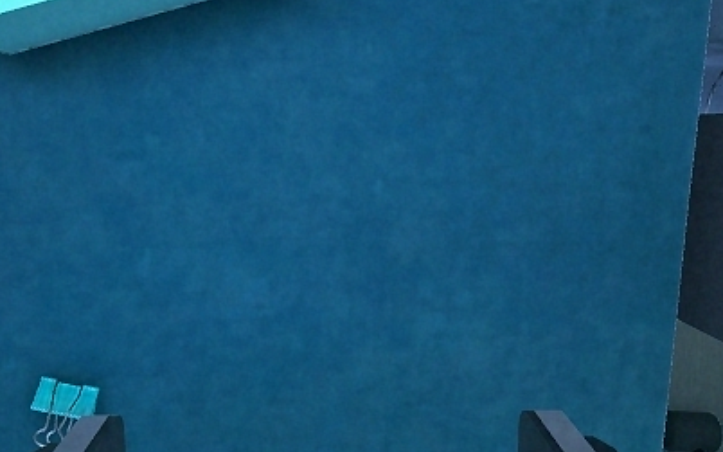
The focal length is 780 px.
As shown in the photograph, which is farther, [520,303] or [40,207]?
[520,303]

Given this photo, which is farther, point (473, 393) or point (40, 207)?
point (473, 393)

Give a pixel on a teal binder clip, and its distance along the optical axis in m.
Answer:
(85, 397), 0.422 m

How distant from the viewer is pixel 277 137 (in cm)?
41.8

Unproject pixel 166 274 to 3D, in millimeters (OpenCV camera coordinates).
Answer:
(-106, 26, 423)

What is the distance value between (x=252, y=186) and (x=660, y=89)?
0.742ft

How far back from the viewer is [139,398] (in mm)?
430

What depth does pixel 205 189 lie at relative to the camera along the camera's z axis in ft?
1.374

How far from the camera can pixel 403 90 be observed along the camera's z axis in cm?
42.0

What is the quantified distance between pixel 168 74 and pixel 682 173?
0.929 ft

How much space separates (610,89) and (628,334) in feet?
0.446

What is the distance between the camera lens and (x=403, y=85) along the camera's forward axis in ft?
1.377

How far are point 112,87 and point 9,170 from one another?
7.1 centimetres

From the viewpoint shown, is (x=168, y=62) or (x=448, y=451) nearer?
(x=168, y=62)

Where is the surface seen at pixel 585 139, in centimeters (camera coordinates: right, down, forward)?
(12.1, -4.7, 43.1)

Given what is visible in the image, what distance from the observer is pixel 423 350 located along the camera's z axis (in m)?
0.439

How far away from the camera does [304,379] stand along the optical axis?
17.16 inches

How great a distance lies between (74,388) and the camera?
42.3cm
